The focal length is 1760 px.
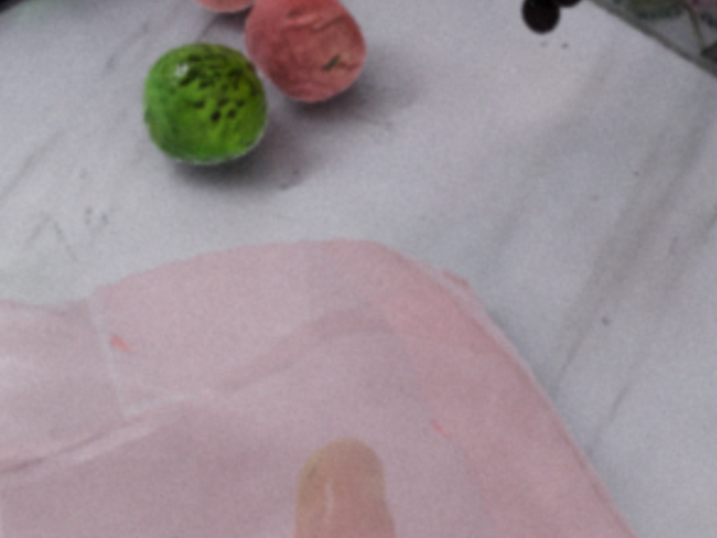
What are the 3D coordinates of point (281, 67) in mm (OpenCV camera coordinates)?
(-46, -120, 1048)

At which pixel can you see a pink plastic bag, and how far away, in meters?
(384, 470), 0.715 meters

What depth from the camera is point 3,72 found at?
43.97 inches

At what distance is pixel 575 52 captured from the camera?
1111 mm

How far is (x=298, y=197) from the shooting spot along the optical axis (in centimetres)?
102.8

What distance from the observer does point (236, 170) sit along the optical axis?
3.432 ft

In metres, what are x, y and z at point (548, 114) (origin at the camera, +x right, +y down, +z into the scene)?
(0.112, -0.093, 1.072)

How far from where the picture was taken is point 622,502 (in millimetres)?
875

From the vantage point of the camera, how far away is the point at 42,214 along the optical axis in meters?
1.024

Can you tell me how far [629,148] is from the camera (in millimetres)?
1049

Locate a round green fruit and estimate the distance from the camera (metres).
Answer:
(214, 119), 1.005 metres

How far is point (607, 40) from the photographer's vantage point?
1.119 meters
